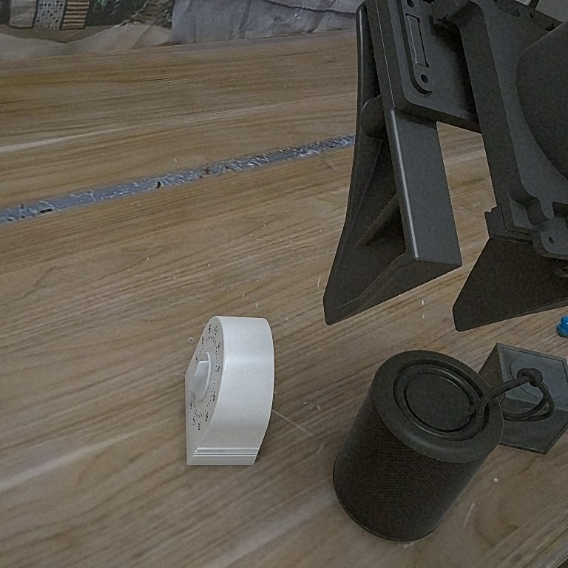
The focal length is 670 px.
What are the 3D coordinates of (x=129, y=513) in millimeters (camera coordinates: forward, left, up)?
(408, 94, -141)

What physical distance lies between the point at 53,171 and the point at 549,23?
50.0cm

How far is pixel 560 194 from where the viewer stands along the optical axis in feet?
0.697

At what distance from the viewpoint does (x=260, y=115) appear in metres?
0.798

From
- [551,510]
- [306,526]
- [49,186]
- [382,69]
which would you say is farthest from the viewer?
[49,186]

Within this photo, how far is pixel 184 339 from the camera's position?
1.702 ft

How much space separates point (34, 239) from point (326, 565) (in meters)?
0.354

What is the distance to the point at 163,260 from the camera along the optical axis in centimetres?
57.9

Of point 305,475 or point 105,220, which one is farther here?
point 105,220

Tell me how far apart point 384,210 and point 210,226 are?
1.360 ft

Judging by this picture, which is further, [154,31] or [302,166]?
[154,31]

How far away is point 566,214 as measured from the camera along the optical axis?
0.718ft

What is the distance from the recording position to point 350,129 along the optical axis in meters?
0.818

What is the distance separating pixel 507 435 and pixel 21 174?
48.4cm

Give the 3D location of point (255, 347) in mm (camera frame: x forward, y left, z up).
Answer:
(412, 18, -39)

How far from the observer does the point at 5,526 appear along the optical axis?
15.26 inches

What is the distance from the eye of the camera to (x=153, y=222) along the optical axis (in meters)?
0.613

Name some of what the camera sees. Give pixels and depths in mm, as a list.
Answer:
- white arched block (213, 426): 409 mm
- black speaker (431, 461): 366 mm
